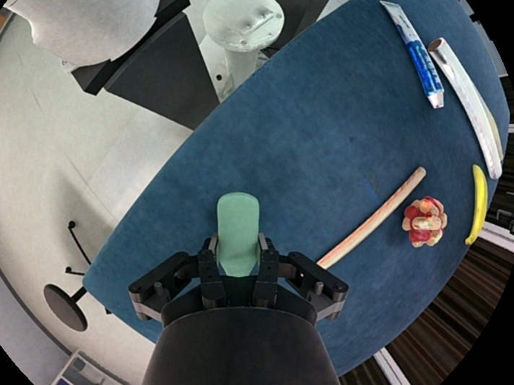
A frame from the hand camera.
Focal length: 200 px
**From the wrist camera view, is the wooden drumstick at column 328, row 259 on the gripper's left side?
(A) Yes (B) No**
B

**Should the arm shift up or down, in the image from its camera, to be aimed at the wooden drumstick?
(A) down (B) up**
A

